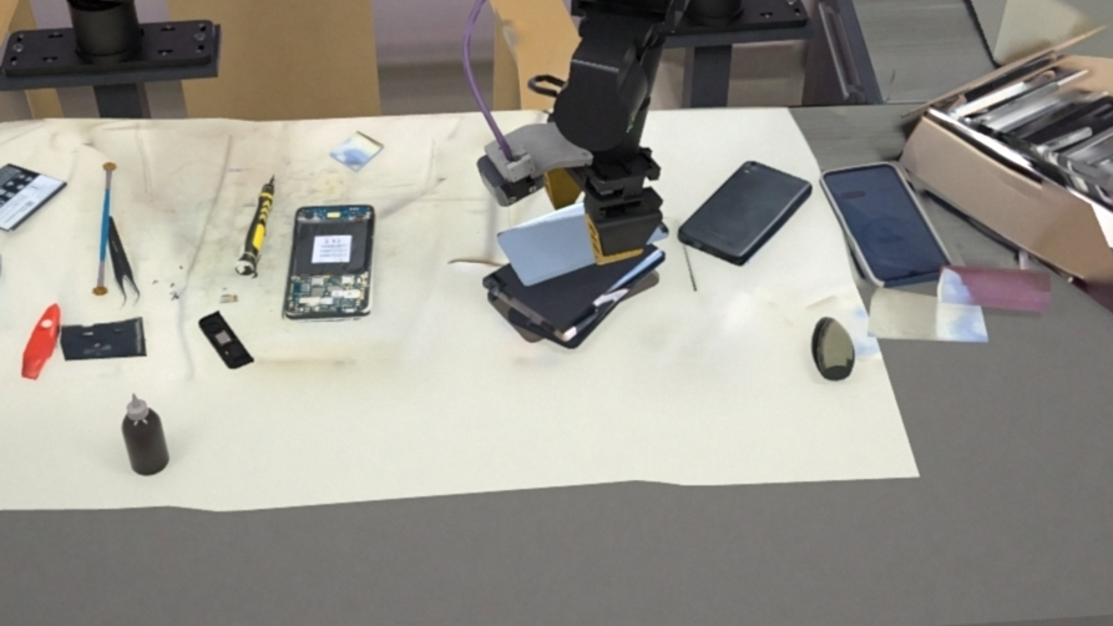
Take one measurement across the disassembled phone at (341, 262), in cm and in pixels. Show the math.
Real size ≈ 7.2 cm
Endpoints: (289, 261), (373, 263)
Apparent size = sqrt((373 - 289)^2 + (263 - 261)^2) = 84 px
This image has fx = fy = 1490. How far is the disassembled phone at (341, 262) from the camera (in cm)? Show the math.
Distance = focal length * real size / apparent size = 1490 * 7.2 / 84 = 127.7 cm
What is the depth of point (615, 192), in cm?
116.0
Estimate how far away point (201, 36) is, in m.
1.51
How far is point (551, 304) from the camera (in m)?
1.22
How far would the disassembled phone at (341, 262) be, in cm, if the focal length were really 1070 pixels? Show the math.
Distance = focal length * real size / apparent size = 1070 * 7.2 / 84 = 91.7 cm
